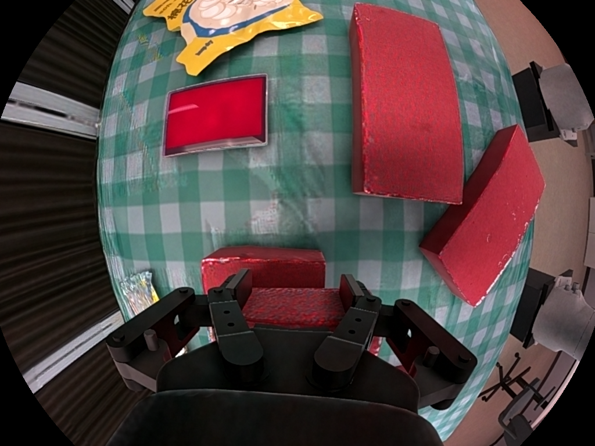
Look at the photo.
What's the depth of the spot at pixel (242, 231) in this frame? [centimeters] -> 23.1 cm
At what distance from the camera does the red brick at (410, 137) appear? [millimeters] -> 171 mm
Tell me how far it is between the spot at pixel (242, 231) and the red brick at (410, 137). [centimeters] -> 19.6 cm
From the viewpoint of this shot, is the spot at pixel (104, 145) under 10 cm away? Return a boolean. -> false
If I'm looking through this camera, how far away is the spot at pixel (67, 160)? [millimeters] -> 193 mm
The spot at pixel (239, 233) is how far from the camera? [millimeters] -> 232 mm
